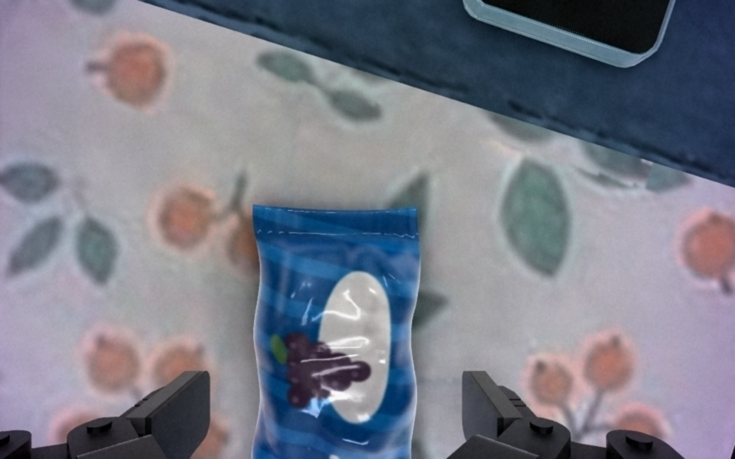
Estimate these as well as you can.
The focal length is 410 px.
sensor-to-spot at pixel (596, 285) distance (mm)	162
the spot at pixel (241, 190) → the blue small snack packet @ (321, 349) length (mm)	72
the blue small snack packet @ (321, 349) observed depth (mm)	128
